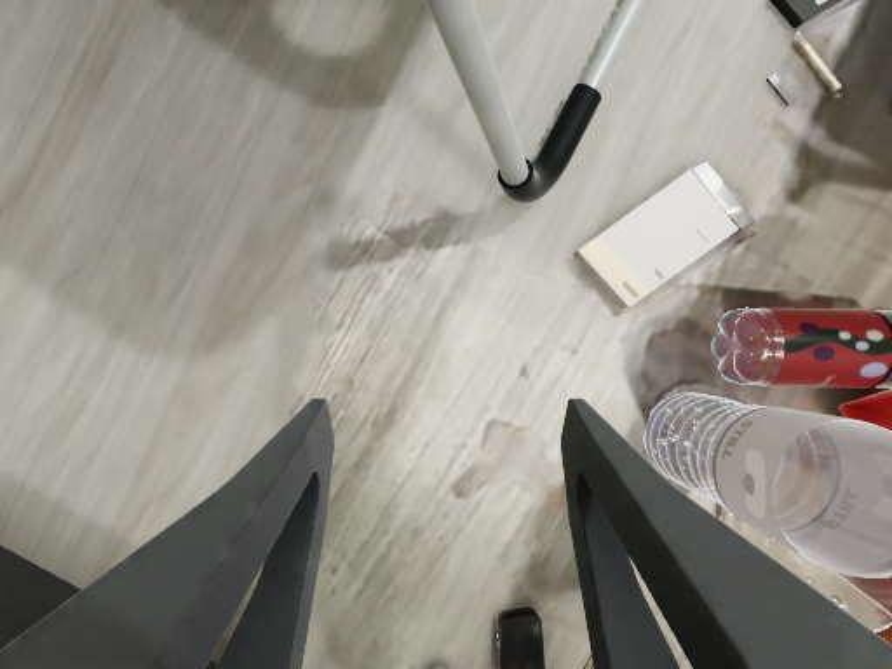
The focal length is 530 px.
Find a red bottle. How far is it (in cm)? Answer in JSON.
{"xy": [776, 342], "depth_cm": 32.1}
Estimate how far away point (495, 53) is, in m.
0.375
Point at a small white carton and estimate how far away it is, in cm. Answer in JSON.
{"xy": [687, 209], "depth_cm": 35.5}
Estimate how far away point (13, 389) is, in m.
0.369
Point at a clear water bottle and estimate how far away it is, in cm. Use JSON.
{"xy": [816, 513], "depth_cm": 19.6}
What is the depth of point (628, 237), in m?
0.355
